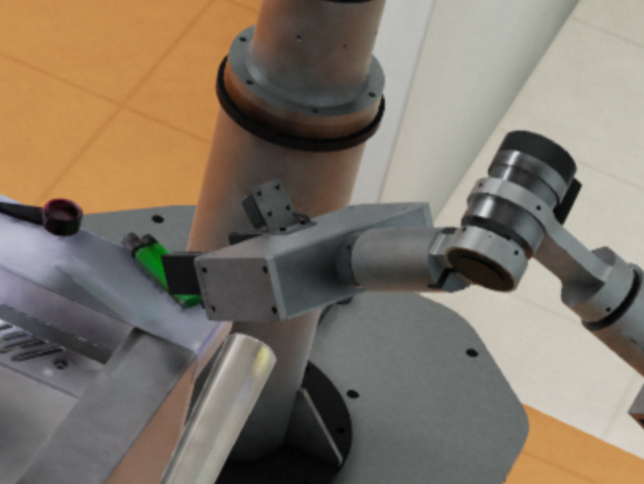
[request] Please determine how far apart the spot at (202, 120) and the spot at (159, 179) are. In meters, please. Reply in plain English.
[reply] About 0.14 m apart.
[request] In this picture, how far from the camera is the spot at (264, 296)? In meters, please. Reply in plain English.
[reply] The camera is 1.97 m from the spot at (264, 296).
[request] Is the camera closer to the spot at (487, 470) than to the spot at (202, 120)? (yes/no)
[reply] yes
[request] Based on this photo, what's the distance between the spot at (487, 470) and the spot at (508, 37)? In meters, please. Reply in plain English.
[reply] I'd say 0.89 m.
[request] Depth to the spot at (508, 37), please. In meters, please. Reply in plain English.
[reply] Looks like 3.59 m.
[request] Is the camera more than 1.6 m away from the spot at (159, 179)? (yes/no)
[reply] yes
